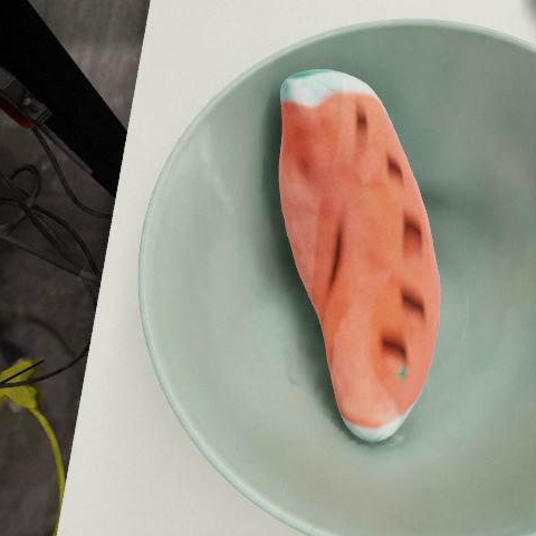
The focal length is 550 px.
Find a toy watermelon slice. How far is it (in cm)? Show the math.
Location: (389, 360)
Edge pixels: (313, 70), (409, 411)
Apparent size = sqrt((409 - 313)**2 + (411 - 70)**2) = 354 px
True size ~ 12.5 cm
Distance = focal length * true size / apparent size = 550 * 12.5 / 354 = 19.4 cm
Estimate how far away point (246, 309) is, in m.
0.219
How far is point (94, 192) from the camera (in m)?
1.110
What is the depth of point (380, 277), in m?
0.193
